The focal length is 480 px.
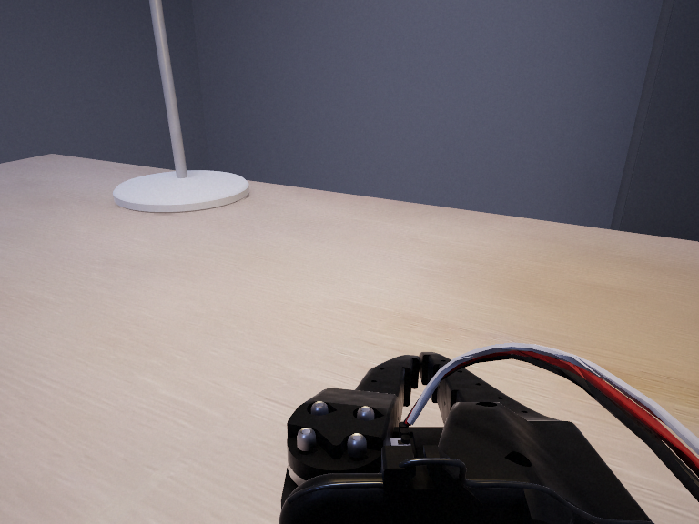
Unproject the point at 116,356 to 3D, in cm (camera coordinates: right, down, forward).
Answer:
(-13.5, 5.4, 28.0)

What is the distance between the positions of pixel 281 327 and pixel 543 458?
233mm

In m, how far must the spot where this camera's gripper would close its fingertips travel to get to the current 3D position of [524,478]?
0.10

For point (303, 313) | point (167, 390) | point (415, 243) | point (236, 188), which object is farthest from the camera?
point (236, 188)

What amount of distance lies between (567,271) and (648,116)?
1.53 metres

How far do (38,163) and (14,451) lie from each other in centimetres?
69.9

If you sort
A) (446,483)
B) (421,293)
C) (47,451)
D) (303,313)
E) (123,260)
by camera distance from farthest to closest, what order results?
(123,260) > (421,293) > (303,313) > (47,451) > (446,483)

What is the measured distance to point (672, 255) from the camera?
1.420 ft

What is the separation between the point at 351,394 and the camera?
112 millimetres

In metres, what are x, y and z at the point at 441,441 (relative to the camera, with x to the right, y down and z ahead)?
(0.018, 0.034, 0.092)

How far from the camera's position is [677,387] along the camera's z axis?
258 mm

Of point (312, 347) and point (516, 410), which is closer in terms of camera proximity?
point (516, 410)

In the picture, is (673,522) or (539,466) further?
(673,522)

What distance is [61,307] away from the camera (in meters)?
0.33

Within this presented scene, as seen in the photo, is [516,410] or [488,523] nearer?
[488,523]

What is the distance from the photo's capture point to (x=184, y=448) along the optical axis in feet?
0.70

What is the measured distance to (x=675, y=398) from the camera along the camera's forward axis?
249mm

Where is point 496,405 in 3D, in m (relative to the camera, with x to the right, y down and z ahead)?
(0.032, 0.032, 0.106)

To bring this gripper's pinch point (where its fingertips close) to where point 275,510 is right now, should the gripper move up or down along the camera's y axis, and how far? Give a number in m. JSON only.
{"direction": "down", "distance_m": 0.060}

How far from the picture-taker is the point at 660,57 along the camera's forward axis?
5.078 feet

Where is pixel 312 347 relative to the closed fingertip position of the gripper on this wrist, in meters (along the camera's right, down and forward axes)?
(-0.032, 0.016, 0.109)

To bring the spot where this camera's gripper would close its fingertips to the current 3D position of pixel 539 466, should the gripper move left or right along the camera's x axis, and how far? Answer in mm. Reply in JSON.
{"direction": "right", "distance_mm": 24}

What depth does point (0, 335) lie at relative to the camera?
11.78 inches

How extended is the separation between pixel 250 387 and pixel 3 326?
0.589 ft

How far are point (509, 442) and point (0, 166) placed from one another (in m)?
0.89

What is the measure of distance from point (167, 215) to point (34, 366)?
0.28 m

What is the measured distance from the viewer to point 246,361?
27.6cm
